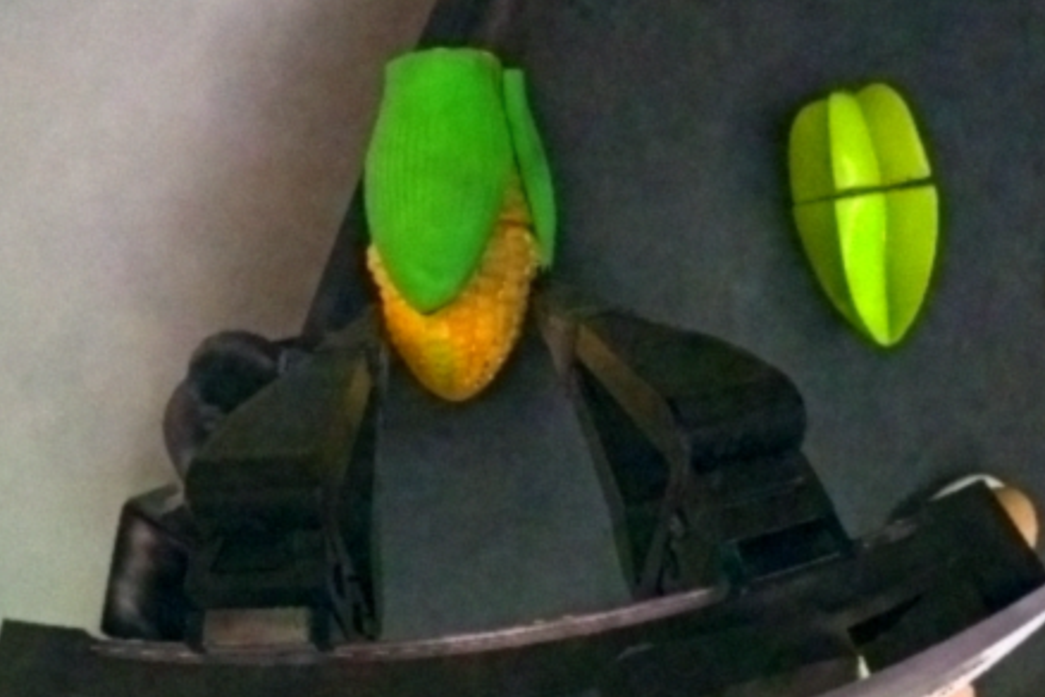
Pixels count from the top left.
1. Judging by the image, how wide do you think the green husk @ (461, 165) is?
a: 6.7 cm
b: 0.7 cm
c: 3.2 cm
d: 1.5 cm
c
